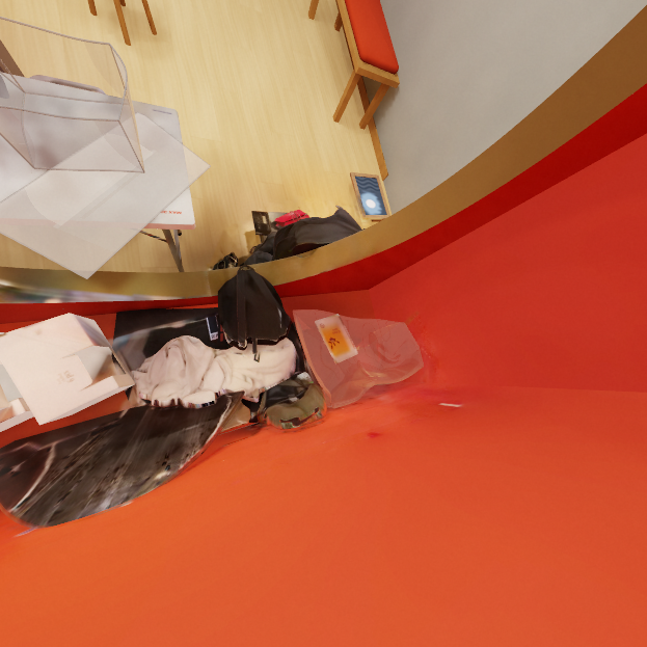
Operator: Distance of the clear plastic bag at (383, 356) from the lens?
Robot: 1211 mm
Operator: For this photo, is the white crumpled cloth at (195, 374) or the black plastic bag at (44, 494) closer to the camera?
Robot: the black plastic bag
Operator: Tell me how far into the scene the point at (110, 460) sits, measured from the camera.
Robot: 709 mm
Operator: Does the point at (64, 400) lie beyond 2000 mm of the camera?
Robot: no
